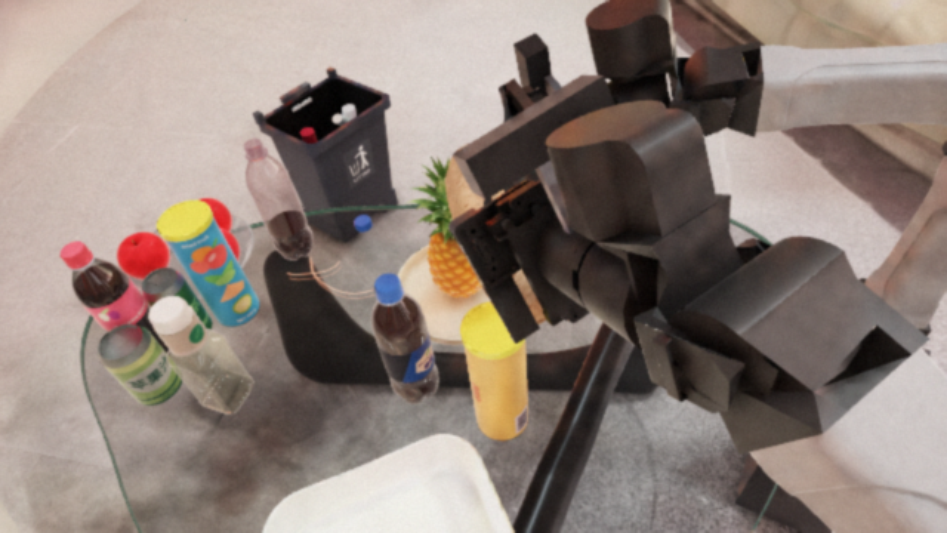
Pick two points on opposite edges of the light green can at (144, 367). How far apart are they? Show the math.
Physical size ≈ 12.2 cm
Edges: (108, 331), (172, 395)
Size in the image = sqrt((172 - 108)^2 + (395 - 331)^2) = 91 px
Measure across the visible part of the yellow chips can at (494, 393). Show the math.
Physical size ≈ 6.5 cm
Edges: (472, 396), (526, 389)
Size in the image = sqrt((526 - 472)^2 + (396 - 389)^2) = 54 px
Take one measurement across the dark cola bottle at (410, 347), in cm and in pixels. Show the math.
Physical size ≈ 6.1 cm
Edges: (382, 357), (430, 341)
Size in the image = sqrt((430 - 382)^2 + (357 - 341)^2) = 51 px
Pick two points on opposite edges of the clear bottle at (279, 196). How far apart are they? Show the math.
Physical size ≈ 6.4 cm
Edges: (256, 207), (295, 190)
Size in the image = sqrt((295 - 256)^2 + (207 - 190)^2) = 43 px
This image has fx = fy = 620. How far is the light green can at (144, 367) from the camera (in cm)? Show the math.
Distance from the camera = focal length * physical size / size in the image = 620 * 12.2 / 91 = 83.1 cm
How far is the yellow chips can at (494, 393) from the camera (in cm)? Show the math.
Distance from the camera = focal length * physical size / size in the image = 620 * 6.5 / 54 = 74.6 cm
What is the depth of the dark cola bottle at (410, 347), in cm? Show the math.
Distance from the camera = focal length * physical size / size in the image = 620 * 6.1 / 51 = 74.2 cm
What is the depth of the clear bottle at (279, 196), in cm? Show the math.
Distance from the camera = focal length * physical size / size in the image = 620 * 6.4 / 43 = 92.3 cm
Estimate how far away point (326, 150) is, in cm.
138.9
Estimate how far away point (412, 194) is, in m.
1.702
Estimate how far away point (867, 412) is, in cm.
22.7
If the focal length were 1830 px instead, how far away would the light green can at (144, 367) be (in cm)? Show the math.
Distance from the camera = focal length * physical size / size in the image = 1830 * 12.2 / 91 = 245.3 cm
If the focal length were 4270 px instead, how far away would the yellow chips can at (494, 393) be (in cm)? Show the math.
Distance from the camera = focal length * physical size / size in the image = 4270 * 6.5 / 54 = 514.0 cm
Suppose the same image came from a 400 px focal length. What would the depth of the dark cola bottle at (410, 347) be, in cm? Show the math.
Distance from the camera = focal length * physical size / size in the image = 400 * 6.1 / 51 = 47.8 cm
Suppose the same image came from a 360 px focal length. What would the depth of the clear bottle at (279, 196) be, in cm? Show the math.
Distance from the camera = focal length * physical size / size in the image = 360 * 6.4 / 43 = 53.6 cm
